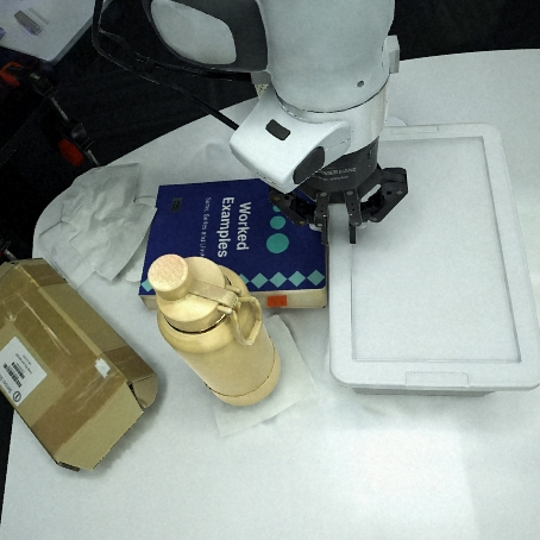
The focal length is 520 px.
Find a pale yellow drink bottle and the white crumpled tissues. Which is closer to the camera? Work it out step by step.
Pale yellow drink bottle: pixel (219, 355), depth ≈ 47.5 cm
White crumpled tissues: pixel (94, 190), depth ≈ 82.6 cm
Comparison: 47.5 < 82.6
Closer to the camera: pale yellow drink bottle
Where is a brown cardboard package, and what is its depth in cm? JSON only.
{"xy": [12, 307], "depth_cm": 68.3}
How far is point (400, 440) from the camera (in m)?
0.596
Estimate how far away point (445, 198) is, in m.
0.598
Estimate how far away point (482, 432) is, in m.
0.587
